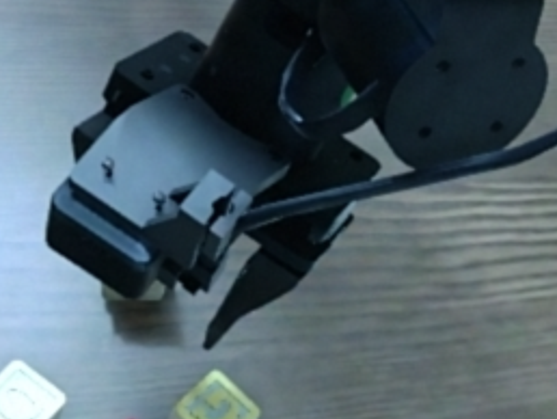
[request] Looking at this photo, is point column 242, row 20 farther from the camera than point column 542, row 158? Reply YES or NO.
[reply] NO
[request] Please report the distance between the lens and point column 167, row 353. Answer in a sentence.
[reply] I'd say 61.9 cm.
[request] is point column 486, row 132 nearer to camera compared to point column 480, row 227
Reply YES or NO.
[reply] YES
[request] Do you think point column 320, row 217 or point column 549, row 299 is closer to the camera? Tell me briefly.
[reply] point column 320, row 217
